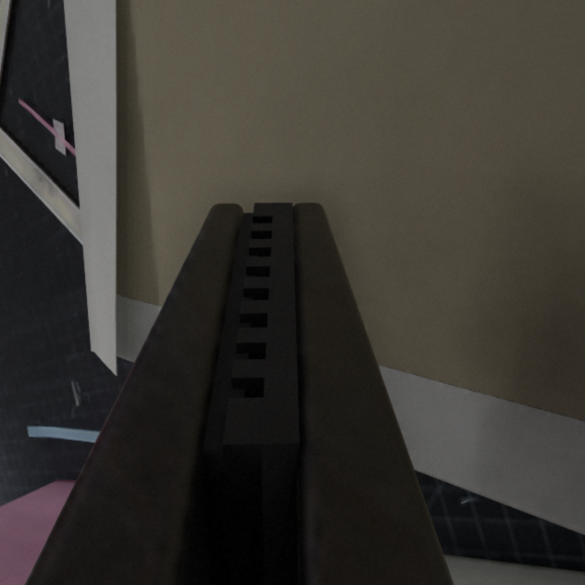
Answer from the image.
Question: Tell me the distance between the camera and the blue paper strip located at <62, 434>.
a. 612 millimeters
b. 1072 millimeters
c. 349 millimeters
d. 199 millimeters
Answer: c

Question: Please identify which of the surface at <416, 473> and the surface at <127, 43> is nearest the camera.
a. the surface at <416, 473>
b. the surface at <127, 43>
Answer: b

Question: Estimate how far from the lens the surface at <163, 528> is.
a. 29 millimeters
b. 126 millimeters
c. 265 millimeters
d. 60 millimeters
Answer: a

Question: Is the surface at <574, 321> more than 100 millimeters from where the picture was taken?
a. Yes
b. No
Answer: b

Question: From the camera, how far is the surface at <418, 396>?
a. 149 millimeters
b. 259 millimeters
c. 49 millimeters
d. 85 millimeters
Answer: d

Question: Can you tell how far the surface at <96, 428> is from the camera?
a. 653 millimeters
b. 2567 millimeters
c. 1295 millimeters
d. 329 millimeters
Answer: d

